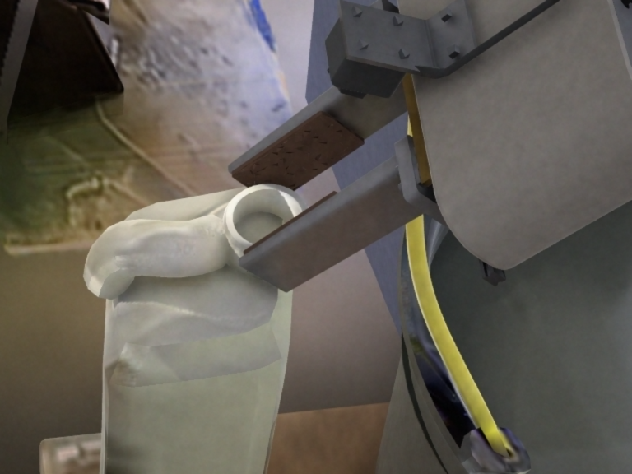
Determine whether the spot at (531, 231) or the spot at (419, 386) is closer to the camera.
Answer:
the spot at (531, 231)
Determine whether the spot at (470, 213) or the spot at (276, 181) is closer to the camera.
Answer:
the spot at (470, 213)
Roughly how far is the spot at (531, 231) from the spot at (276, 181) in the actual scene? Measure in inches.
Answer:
5.6 inches
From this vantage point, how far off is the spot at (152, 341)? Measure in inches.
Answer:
30.5 inches
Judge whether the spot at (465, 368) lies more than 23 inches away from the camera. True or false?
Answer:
true
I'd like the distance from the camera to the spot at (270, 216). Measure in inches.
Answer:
31.8 inches
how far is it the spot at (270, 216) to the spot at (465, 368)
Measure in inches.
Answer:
3.8 inches
